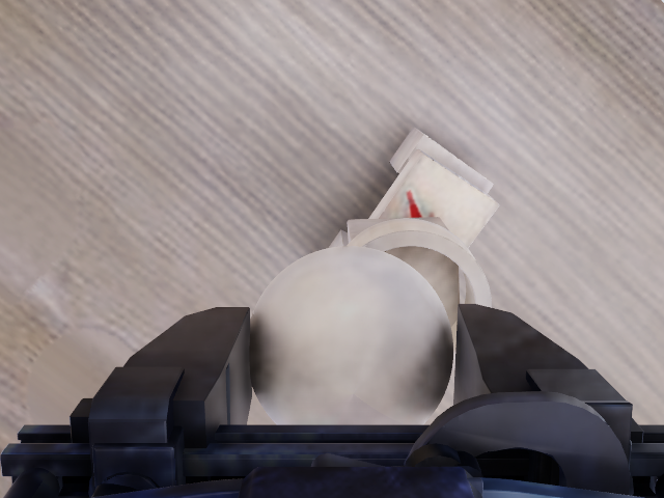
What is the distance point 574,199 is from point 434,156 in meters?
0.07

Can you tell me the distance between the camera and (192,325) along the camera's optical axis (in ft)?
0.47

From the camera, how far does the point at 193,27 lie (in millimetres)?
274

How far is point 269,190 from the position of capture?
28.9 centimetres

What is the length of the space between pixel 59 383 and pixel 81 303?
0.04m

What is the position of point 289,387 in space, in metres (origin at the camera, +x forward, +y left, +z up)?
(0.146, 0.008, -0.026)

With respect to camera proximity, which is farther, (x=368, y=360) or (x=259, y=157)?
(x=259, y=157)

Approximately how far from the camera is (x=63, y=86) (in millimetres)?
278

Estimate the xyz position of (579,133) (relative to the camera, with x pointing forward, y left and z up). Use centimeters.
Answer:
(28.5, -8.9, 4.2)

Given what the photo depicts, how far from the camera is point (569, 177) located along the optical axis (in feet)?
0.95

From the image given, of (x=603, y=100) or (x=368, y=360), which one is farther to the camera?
(x=603, y=100)

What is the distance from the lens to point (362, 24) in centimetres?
27.5

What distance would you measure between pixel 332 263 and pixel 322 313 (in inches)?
0.48

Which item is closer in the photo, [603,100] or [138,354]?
[138,354]

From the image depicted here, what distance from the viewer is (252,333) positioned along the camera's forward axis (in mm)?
155

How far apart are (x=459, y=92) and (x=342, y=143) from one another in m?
0.04

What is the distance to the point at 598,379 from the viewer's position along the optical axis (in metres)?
0.12
